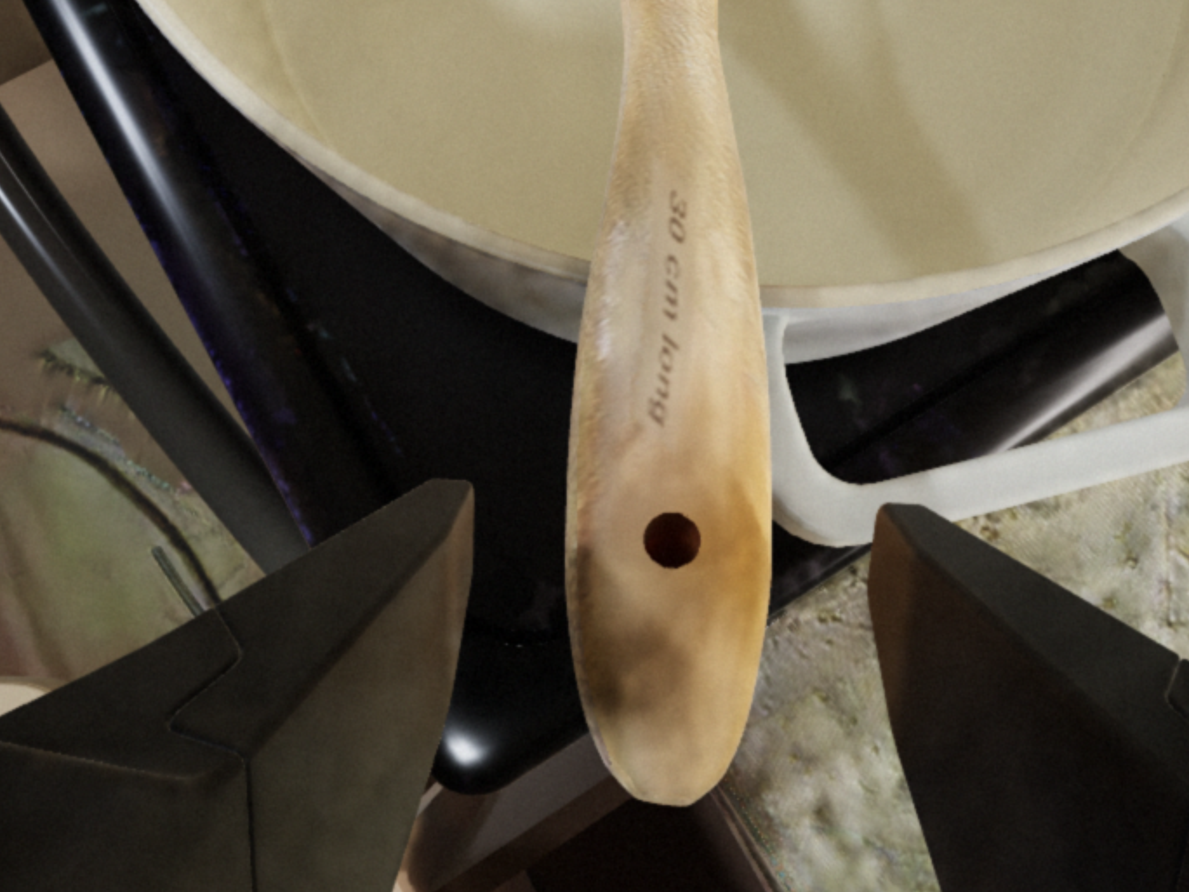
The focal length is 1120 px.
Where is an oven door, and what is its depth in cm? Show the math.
Pixel: (127, 366)
Endpoints: (73, 334), (133, 290)
Apparent size = sqrt((133 - 73)**2 + (334 - 290)**2) = 74 px
Physical size ~ 2.2 cm
Depth = focal length * physical size / apparent size = 1120 * 2.2 / 74 = 33.3 cm
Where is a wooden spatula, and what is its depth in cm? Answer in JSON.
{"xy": [696, 390], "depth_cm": 12.5}
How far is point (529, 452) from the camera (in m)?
0.274
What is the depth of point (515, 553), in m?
0.267
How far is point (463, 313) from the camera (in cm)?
28.2
